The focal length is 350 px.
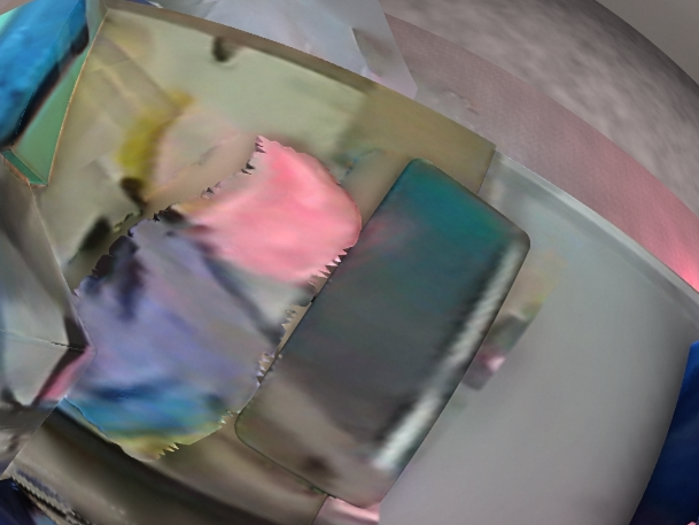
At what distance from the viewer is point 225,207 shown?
0.159 m

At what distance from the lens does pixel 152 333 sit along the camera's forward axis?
0.137 metres

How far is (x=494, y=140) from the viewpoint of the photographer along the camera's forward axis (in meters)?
1.081

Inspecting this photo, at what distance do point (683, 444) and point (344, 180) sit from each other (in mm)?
267

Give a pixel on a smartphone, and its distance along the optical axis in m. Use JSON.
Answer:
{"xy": [333, 431], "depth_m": 0.136}

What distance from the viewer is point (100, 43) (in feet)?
0.688

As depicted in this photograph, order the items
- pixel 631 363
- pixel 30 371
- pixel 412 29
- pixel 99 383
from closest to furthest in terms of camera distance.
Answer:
pixel 30 371, pixel 99 383, pixel 631 363, pixel 412 29

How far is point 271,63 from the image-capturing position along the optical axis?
0.680ft

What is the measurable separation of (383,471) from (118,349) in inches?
4.98

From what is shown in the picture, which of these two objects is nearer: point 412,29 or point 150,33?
point 150,33

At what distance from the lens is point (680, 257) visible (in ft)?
3.371

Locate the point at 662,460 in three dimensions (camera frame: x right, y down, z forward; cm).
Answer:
(19.7, 13.1, 13.7)

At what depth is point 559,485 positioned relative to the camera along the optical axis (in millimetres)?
139

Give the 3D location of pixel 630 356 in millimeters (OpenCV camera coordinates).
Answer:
(172, 60, 164)

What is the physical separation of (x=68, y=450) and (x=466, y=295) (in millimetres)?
222

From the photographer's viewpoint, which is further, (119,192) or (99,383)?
(119,192)

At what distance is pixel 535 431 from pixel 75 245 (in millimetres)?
267

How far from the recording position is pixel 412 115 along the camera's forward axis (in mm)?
202
